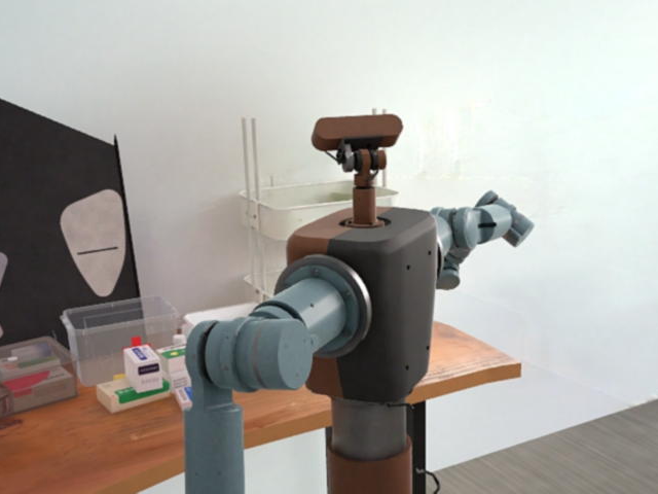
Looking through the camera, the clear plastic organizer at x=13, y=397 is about 1.94 m away.
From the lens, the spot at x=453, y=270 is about 2.16 m away.
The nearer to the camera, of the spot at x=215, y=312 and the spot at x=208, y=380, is the spot at x=208, y=380.
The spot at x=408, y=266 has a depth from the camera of 1.37 m.
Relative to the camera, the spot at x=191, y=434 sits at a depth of 1.12 m.
